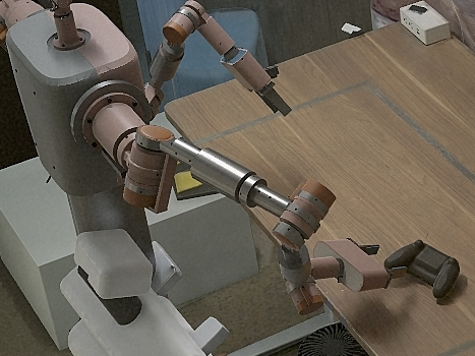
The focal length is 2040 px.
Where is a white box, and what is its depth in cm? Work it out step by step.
Location: (416, 20)
Endpoints: (414, 35), (435, 10)
Apparent size = √((435 - 414)² + (35 - 10)²) = 33 px
Physical size ≈ 8.5 cm
Distance from the camera = focal length · physical size / apparent size = 2040 · 8.5 / 33 = 525.5 cm
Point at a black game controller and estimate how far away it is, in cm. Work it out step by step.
Location: (440, 268)
Endpoints: (397, 249), (454, 284)
Apparent size = √((454 - 397)² + (284 - 249)²) = 67 px
Physical size ≈ 14.9 cm
Distance from the camera = focal length · physical size / apparent size = 2040 · 14.9 / 67 = 453.7 cm
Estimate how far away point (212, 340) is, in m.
4.289
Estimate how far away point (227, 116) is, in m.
4.939
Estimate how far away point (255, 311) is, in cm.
573.2
